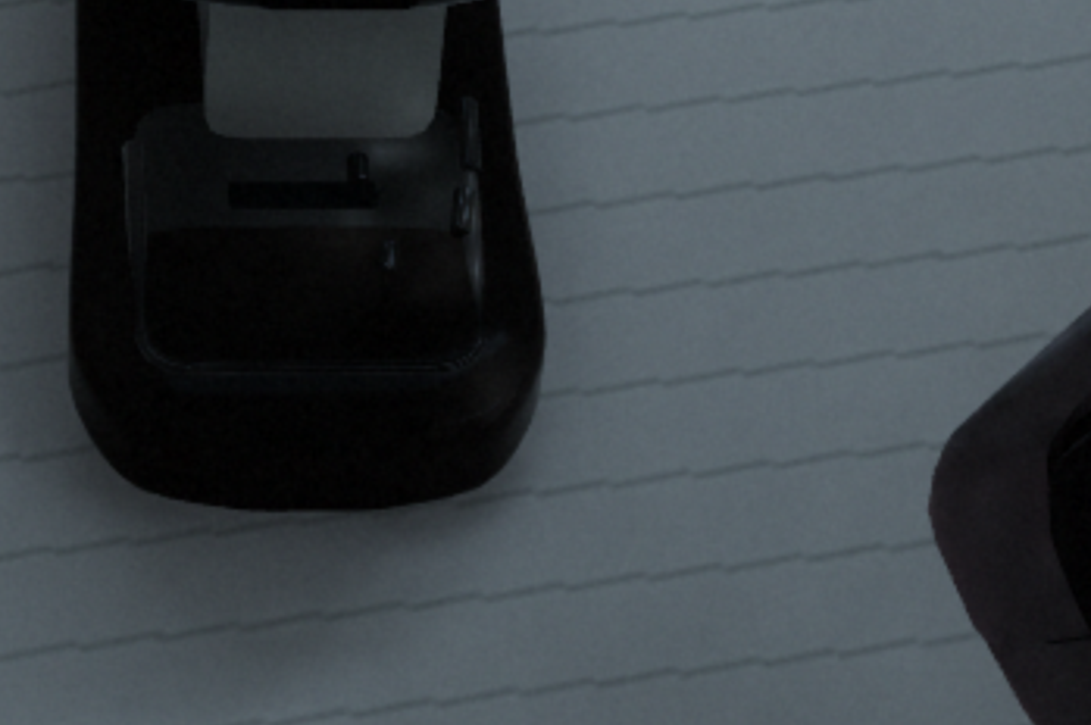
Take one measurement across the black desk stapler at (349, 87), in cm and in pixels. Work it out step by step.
Real size ≈ 2.9 cm
Opposite edges: (75, 87), (509, 87)
Size in the image = 509 − 75 = 434 px
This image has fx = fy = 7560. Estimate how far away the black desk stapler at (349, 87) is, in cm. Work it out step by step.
Depth = focal length × real size ÷ size in the image = 7560 × 2.9 ÷ 434 = 50.5 cm
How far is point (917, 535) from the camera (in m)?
0.496
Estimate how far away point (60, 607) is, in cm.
49.0
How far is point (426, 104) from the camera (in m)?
0.485
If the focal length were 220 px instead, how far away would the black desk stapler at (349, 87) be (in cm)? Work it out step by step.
Depth = focal length × real size ÷ size in the image = 220 × 2.9 ÷ 434 = 1.5 cm
